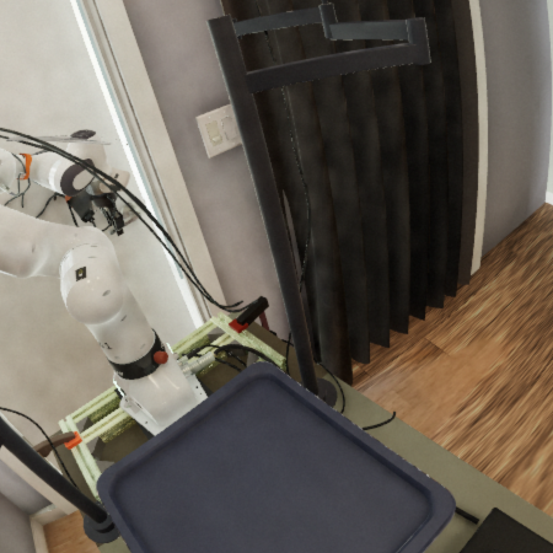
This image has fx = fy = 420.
**What distance separates the spot at (98, 349) from the camera?
Options: 77 cm | 137 cm | 437 cm | 245 cm**
137 cm

**How far are the spot at (302, 32) and the spot at (548, 548) from each other?
Options: 127 cm | 405 cm | 226 cm | 71 cm**
127 cm

**Check which of the spot at (302, 32) and the spot at (548, 548) is farther from the camera.
Options: the spot at (548, 548) | the spot at (302, 32)**
the spot at (302, 32)

**How far is the spot at (349, 377) from me, looking through this camera?
Options: 165 cm | 343 cm**
165 cm

**Which lies at a shorter distance from the camera: the spot at (291, 395) or the spot at (336, 294)?
Options: the spot at (336, 294) | the spot at (291, 395)**
the spot at (291, 395)

